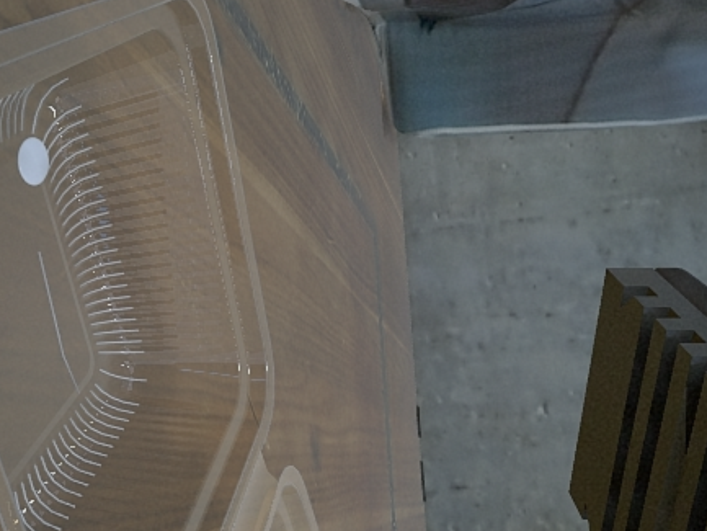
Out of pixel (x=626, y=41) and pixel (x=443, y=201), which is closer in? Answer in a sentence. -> In the comparison between pixel (x=626, y=41) and pixel (x=443, y=201), the closer to the camera is pixel (x=626, y=41).
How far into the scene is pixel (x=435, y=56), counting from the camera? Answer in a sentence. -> The distance between the camera and pixel (x=435, y=56) comes out to 89.9 centimeters.
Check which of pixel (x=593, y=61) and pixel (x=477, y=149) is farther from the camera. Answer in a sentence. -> Ranking pixel (x=593, y=61) and pixel (x=477, y=149) by depth, the farther comes out as pixel (x=477, y=149).
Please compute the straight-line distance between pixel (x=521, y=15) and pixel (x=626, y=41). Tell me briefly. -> The distance of pixel (x=521, y=15) from pixel (x=626, y=41) is about 11.6 centimeters.
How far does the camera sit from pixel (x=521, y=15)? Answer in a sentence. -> From where the picture was taken, pixel (x=521, y=15) is about 84.7 centimeters away.
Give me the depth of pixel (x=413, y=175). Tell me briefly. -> Pixel (x=413, y=175) lies at roughly 102.7 centimeters from the camera.
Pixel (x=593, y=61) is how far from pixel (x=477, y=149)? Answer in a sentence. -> The vector from pixel (x=477, y=149) to pixel (x=593, y=61) has a length of 19.7 centimeters.
